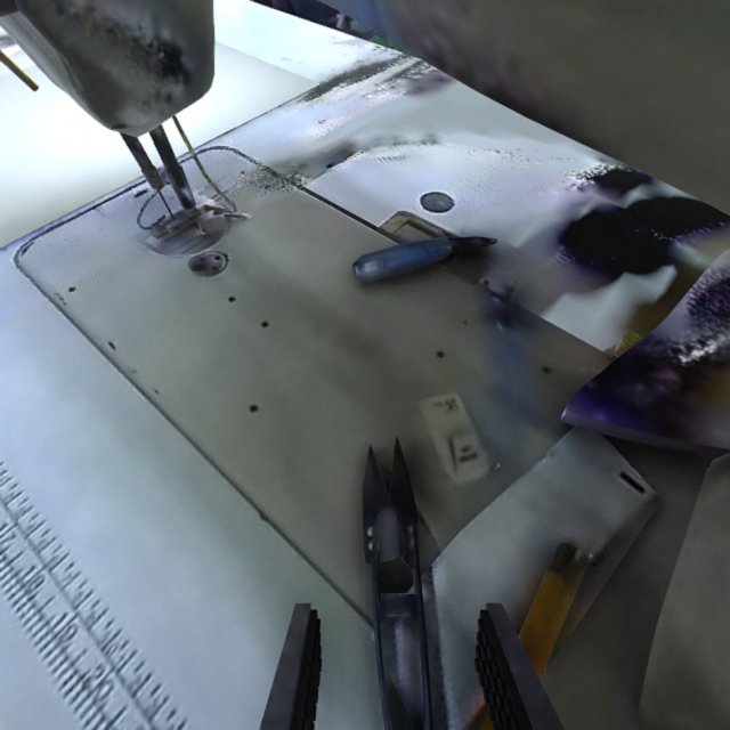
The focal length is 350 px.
depth reading for the spot at (119, 155) ... 0.287 m
the orange pencil @ (550, 601) observed depth ... 0.130 m
the spot at (590, 513) depth estimate ... 0.155 m
